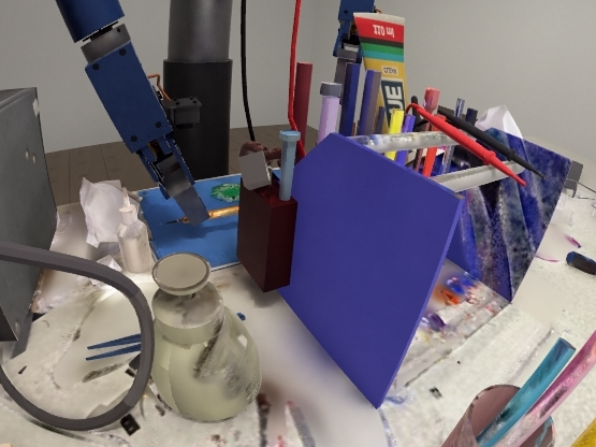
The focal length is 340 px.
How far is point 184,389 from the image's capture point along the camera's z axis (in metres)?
0.175

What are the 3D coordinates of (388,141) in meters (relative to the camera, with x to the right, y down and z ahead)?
(0.065, -0.059, 0.238)

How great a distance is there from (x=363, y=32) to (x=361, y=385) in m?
0.298

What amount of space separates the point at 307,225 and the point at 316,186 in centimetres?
3.3

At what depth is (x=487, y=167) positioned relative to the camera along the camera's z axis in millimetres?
235

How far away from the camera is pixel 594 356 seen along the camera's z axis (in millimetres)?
112

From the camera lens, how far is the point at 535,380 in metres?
0.132

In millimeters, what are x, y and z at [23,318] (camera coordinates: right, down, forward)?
(-227, 82, 214)

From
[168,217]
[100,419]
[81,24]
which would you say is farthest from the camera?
[168,217]

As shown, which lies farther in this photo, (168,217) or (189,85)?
(189,85)

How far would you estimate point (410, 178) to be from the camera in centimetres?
15.1

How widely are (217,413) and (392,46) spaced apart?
0.340 m

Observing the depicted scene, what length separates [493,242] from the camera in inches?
12.75

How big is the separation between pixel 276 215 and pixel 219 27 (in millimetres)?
561

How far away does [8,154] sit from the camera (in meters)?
0.210

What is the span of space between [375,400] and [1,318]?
0.918 feet

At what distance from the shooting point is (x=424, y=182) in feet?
0.474

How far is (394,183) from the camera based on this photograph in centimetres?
16.1

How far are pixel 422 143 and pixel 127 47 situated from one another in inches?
9.49

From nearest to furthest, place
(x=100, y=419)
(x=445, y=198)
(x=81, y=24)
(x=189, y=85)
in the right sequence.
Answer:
1. (x=445, y=198)
2. (x=100, y=419)
3. (x=81, y=24)
4. (x=189, y=85)

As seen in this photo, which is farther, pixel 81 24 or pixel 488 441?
pixel 81 24

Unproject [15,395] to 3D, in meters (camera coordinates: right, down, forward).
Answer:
(-0.196, 0.123, 0.161)

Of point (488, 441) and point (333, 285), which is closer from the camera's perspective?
point (488, 441)
